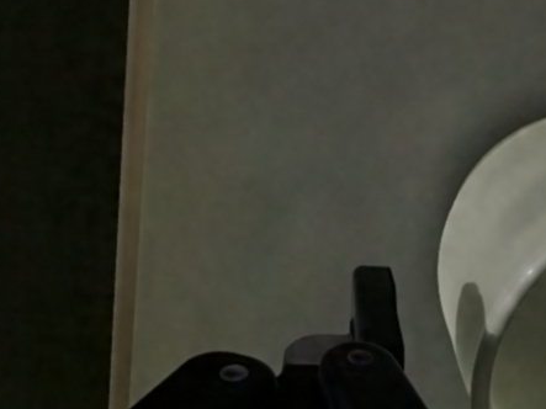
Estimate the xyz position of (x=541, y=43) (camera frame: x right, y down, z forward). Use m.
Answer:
(0.076, -0.045, 0.233)

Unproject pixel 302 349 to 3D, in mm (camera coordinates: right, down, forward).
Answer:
(5, 24, 137)

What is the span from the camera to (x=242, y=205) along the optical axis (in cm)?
25.3

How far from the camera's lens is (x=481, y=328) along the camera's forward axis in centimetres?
16.2

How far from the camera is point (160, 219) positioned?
0.842 feet

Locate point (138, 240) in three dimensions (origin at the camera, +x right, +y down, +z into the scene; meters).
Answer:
(-0.040, 0.011, 0.259)

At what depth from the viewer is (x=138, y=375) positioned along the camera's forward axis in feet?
0.90

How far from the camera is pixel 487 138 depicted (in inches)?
9.52

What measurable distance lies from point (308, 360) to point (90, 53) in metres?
0.59

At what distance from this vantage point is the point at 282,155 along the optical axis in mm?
248

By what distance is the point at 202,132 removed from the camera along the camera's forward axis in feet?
0.81

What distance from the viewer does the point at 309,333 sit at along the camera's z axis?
265mm

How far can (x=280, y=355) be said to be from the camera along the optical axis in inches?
10.55
